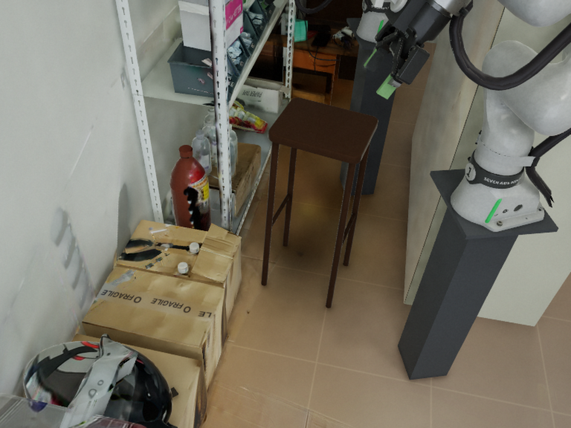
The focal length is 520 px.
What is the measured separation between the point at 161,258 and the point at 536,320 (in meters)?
1.405

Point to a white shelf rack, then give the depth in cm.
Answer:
(162,74), 178.2 cm

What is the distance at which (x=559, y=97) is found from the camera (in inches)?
38.07

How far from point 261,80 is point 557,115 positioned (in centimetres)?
206.2

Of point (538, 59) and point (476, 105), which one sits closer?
point (538, 59)

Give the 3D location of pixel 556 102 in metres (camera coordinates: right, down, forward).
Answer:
(0.500, -0.205, 0.968)

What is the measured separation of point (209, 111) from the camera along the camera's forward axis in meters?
2.210

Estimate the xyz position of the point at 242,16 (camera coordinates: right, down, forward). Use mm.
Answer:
(-145, -657, 1746)

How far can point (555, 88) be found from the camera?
38.48 inches

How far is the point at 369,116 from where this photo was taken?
5.562 feet

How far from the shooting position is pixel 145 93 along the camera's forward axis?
1.693m

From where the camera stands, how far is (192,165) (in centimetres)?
187.7

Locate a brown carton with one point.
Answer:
(242, 181)

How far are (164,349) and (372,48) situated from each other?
126.1 centimetres

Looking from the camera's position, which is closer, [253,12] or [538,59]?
[538,59]

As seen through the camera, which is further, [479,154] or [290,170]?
[290,170]

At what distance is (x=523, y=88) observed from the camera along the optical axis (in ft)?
3.347

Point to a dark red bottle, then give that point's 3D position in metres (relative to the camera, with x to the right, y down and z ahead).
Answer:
(186,193), at (-0.358, -0.074, 1.907)

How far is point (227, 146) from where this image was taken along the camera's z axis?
1765mm

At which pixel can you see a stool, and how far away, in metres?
(333, 131), 1.623 metres

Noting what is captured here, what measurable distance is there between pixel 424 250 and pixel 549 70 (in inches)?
36.17
